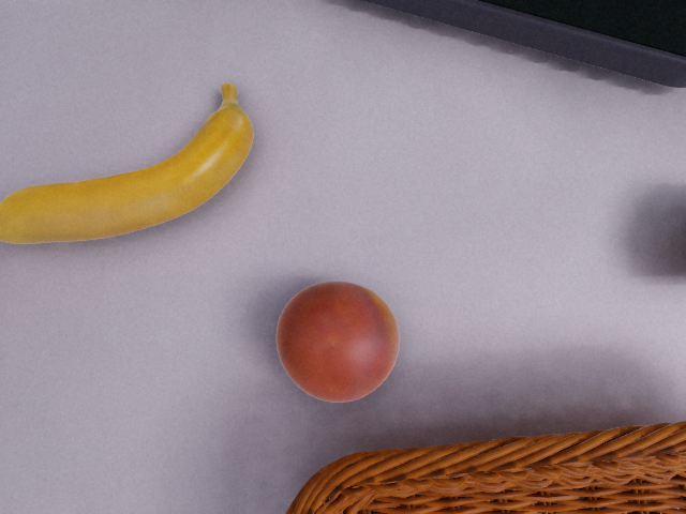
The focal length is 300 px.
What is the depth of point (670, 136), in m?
0.229
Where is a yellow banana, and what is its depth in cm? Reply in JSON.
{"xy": [112, 213], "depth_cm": 17.9}
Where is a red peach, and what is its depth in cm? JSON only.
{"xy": [313, 339], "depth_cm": 13.8}
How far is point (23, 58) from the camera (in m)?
0.252
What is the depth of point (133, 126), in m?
0.234
